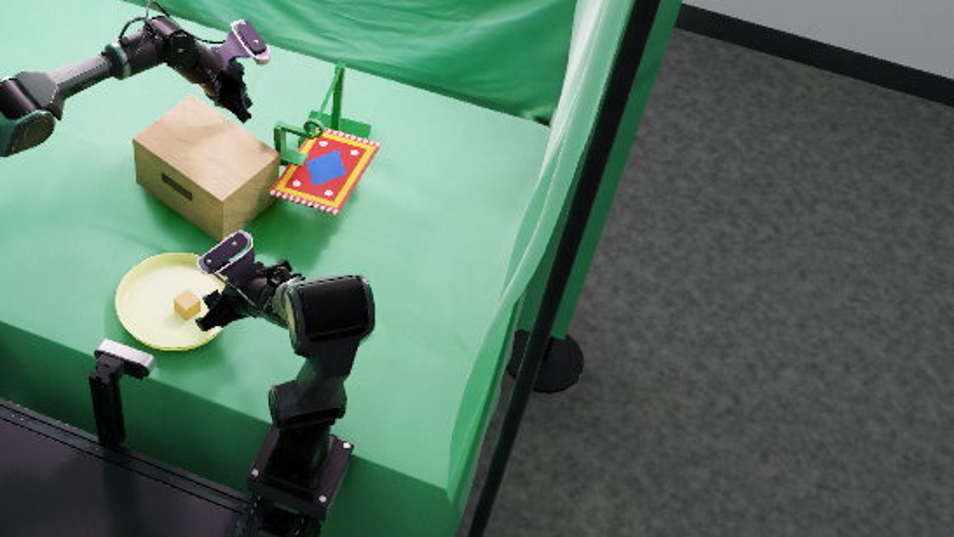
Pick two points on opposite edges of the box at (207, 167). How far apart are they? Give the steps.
Physical span ≈ 23.4 cm
Edge pixels: (148, 126), (264, 208)
Span in the image = √((264 - 148)² + (208 - 126)²) = 142 px
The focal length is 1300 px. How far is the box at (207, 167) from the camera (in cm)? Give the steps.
Distance from the camera = focal length · physical span / span in the image = 1300 · 23.4 / 142 = 214.2 cm
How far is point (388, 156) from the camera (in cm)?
225.6
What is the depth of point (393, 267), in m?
2.102
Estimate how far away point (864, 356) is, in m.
2.943
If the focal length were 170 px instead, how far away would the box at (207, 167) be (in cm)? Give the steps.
Distance from the camera = focal length · physical span / span in the image = 170 · 23.4 / 142 = 28.0 cm
